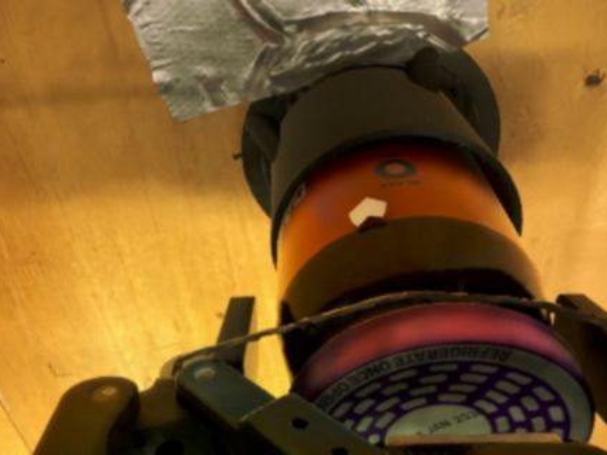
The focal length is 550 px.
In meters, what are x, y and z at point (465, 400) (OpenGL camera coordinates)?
(0.033, -0.035, -0.112)

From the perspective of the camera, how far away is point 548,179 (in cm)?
23.9

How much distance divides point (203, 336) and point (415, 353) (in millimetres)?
205

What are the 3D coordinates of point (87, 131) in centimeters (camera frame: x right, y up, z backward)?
(-8.8, 3.9, -22.2)

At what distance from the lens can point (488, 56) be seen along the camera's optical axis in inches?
8.17

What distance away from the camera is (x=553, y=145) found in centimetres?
22.9

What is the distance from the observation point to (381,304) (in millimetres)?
116

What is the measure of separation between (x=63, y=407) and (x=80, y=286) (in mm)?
181

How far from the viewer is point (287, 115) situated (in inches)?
8.07

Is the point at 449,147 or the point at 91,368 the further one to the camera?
the point at 91,368

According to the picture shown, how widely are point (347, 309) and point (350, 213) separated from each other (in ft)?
0.098

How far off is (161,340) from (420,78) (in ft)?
0.623

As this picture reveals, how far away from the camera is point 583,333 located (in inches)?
5.55

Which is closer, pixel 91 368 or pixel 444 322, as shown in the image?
pixel 444 322

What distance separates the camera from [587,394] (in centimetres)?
11.0

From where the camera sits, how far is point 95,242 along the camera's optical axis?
0.254 meters

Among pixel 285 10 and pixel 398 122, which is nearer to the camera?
pixel 398 122
